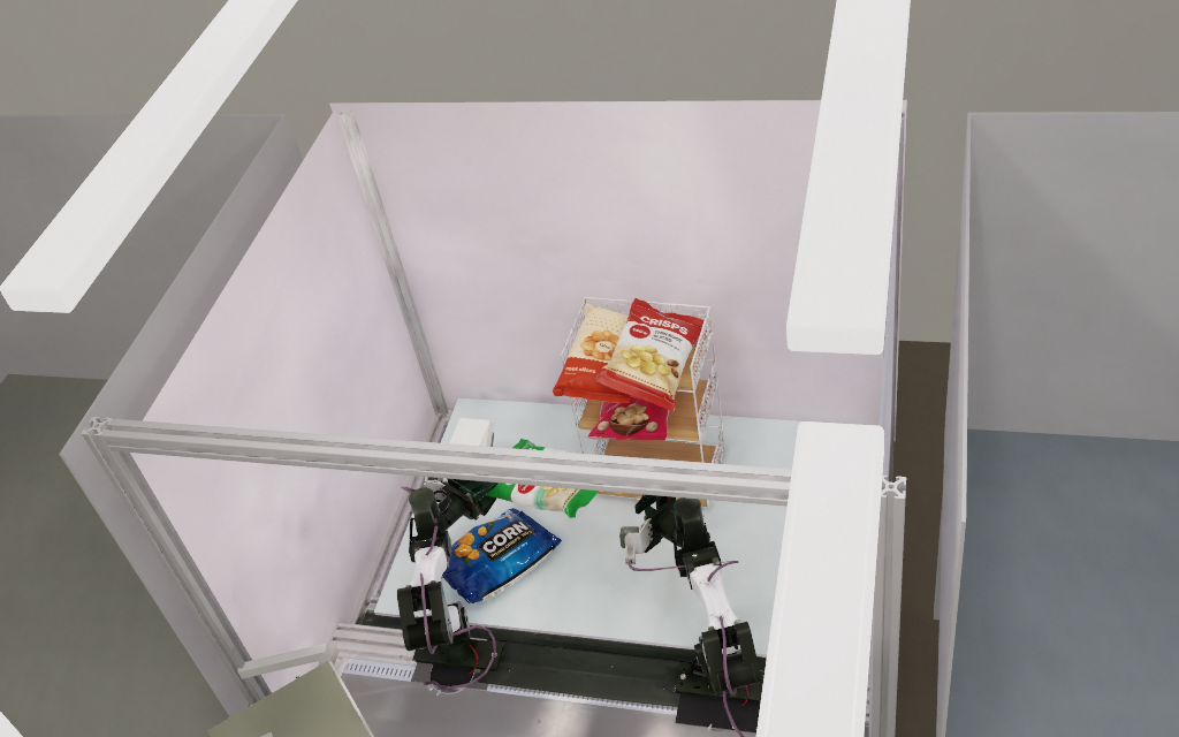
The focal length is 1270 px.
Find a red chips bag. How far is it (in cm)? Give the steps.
Location: (658, 363)
Endpoints: (619, 339), (685, 364)
Span in the image = √((685 − 619)² + (364 − 339)²) = 71 px
Physical span ≈ 15.6 cm
Depth = focal length × physical span ÷ span in the image = 1270 × 15.6 ÷ 71 = 279.0 cm
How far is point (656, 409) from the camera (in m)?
2.920
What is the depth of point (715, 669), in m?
2.375
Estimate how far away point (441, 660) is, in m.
2.875
